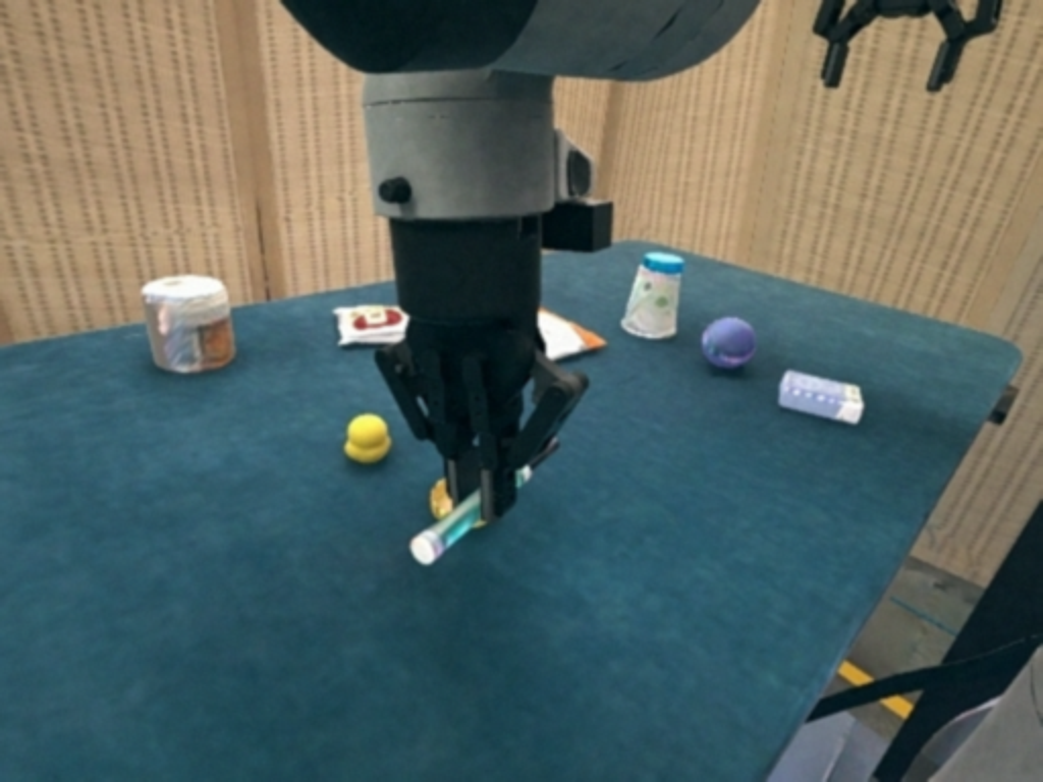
* **true width of the purple ball located at <732, 345>:** 5.5 cm.
* **the purple ball located at <732, 345> z-depth:** 64.0 cm.
